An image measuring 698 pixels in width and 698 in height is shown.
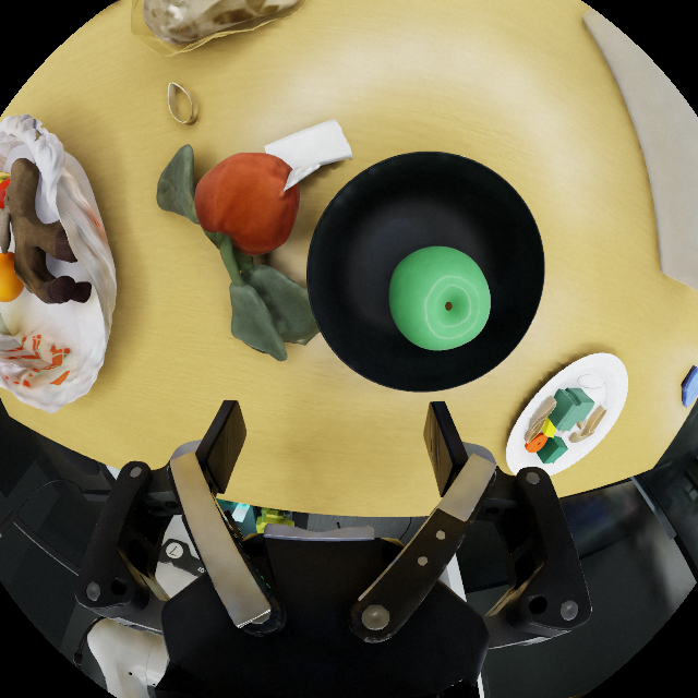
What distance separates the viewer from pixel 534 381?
0.966 feet

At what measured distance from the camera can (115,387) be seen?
0.979 feet

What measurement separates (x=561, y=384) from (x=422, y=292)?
0.26 meters

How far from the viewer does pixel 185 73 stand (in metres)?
0.15

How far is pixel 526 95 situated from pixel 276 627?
36.3 cm

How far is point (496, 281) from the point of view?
0.720 ft

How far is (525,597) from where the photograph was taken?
0.04 metres

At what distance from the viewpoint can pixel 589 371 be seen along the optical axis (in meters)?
0.29

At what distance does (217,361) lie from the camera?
280 millimetres

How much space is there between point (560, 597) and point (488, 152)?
0.28 metres

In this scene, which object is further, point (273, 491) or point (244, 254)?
point (273, 491)

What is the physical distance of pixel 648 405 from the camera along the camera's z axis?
0.33 m

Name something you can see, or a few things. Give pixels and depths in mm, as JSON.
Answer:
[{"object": "plush vegetable", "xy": [243, 193], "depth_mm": 151}, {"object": "green notched block", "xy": [568, 413], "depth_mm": 274}, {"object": "green fruit", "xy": [440, 287], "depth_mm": 173}, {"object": "loose rubber band", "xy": [194, 112], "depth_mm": 162}, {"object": "brown plush moose", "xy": [55, 233], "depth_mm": 167}]

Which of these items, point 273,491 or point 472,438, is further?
point 273,491

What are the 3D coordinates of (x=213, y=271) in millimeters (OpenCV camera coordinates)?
(-124, -71, 237)

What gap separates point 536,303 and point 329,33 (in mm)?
285

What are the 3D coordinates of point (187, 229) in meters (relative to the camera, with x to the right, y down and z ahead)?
(-0.147, -0.108, 0.218)

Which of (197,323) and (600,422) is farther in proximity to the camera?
(600,422)
